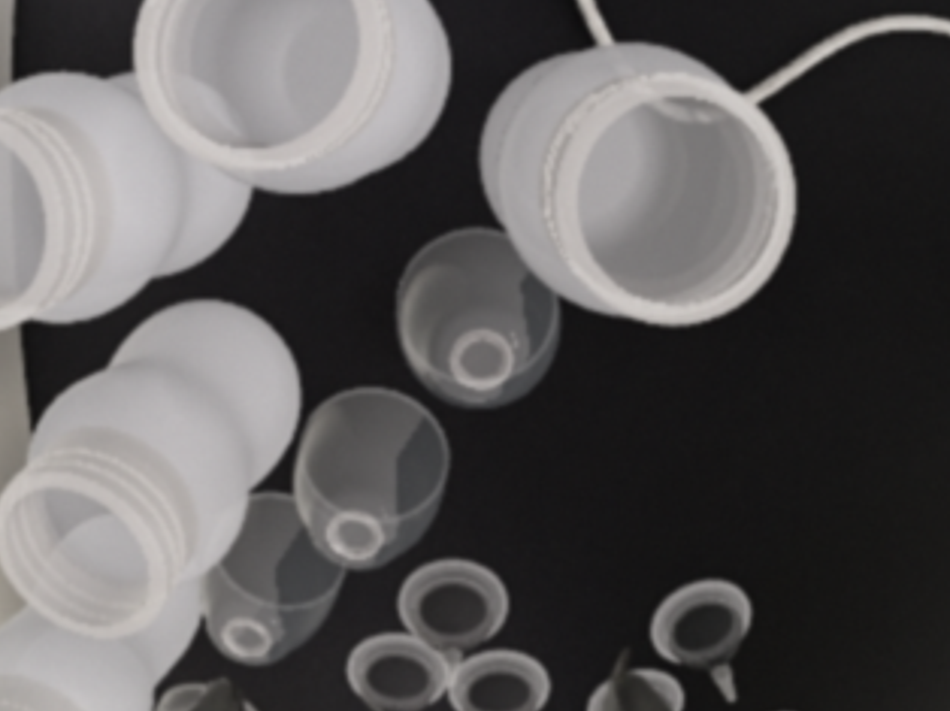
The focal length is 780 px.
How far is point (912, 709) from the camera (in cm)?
26.1
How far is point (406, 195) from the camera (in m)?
0.207
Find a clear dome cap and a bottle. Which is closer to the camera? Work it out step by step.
Clear dome cap: pixel (491, 355), depth ≈ 17.3 cm
Bottle: pixel (119, 464), depth ≈ 13.4 cm
Depths: 13.4 < 17.3
Closer to the camera: bottle
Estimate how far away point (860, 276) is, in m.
0.207
